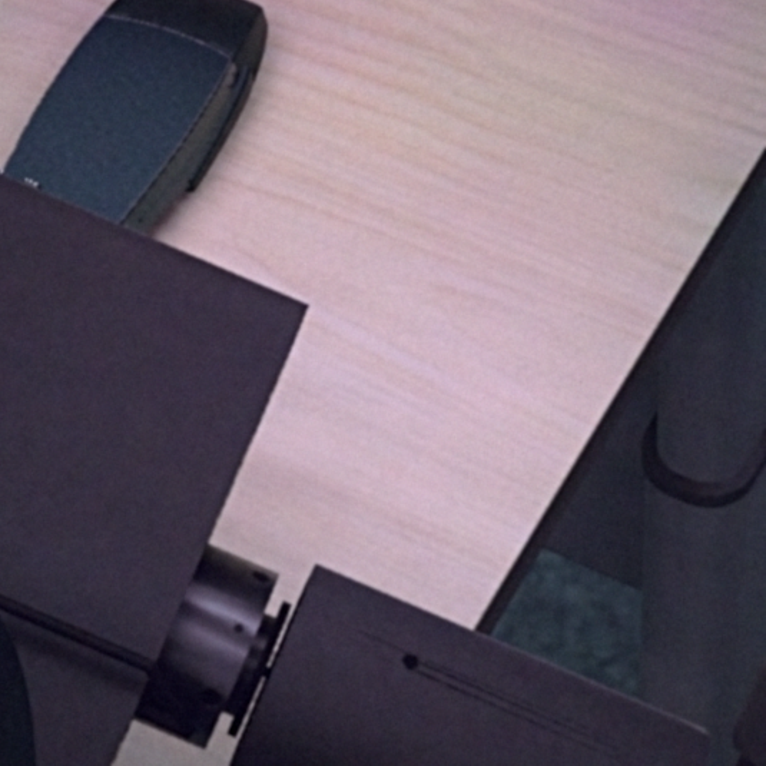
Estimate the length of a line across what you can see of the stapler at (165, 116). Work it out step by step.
Physical size ≈ 5.1 cm
Opposite edges: (73, 49), (218, 154)
Apparent size = √((218 − 73)² + (154 − 49)²) = 179 px
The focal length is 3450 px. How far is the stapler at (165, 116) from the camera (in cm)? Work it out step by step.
Depth = focal length × physical size / apparent size = 3450 × 5.1 / 179 = 98.3 cm
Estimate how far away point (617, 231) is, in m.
0.930
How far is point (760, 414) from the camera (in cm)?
118.1
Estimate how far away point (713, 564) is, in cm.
122.1
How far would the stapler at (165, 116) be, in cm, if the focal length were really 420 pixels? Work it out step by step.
Depth = focal length × physical size / apparent size = 420 × 5.1 / 179 = 12.0 cm
